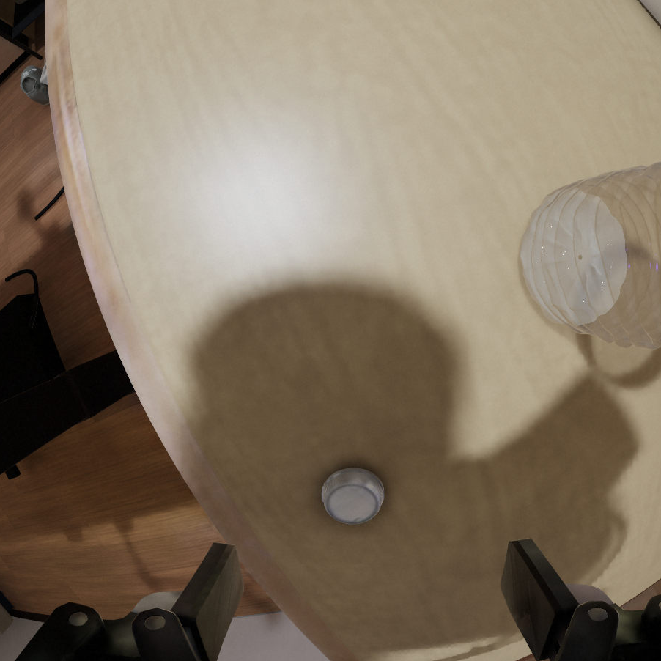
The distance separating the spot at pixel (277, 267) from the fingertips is 11.5 centimetres.
